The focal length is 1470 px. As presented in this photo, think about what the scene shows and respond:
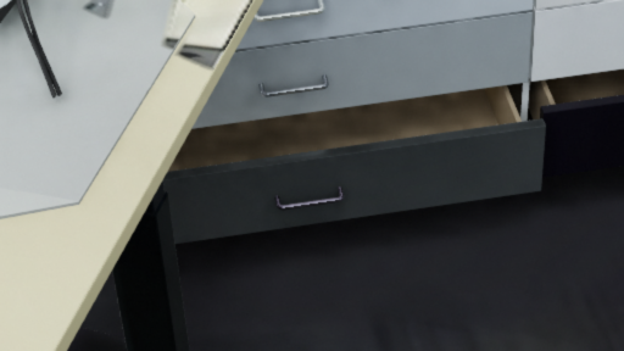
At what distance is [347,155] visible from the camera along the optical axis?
7.470 feet

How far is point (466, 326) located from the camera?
2.34m

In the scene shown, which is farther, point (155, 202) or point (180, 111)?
point (155, 202)

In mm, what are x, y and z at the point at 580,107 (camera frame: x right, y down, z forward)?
(427, -107, 2330)

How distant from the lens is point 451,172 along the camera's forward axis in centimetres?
233.6

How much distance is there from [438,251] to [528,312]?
0.20 meters

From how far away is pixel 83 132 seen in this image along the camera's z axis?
4.994 feet

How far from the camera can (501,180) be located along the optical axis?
2366 millimetres

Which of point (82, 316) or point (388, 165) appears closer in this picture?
point (82, 316)

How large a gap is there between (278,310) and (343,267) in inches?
5.54

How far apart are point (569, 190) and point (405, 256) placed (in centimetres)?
32.9

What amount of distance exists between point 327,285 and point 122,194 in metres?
1.00

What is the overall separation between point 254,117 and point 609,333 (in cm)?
65.8

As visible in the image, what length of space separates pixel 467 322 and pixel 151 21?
903 millimetres

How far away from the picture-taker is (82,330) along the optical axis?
2254mm

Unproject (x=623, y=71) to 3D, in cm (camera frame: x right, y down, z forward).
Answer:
(54.7, -18.3, 257.7)

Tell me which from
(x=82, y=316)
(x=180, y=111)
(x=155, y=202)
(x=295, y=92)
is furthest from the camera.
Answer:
(x=295, y=92)

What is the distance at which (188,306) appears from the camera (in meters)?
2.40

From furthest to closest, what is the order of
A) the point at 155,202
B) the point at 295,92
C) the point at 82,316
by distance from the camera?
the point at 295,92 → the point at 155,202 → the point at 82,316

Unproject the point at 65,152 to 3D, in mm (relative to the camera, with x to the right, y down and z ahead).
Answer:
(-252, -23, 1499)

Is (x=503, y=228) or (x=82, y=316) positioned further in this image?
(x=503, y=228)

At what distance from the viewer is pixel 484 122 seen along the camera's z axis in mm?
2494

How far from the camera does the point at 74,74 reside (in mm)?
1597
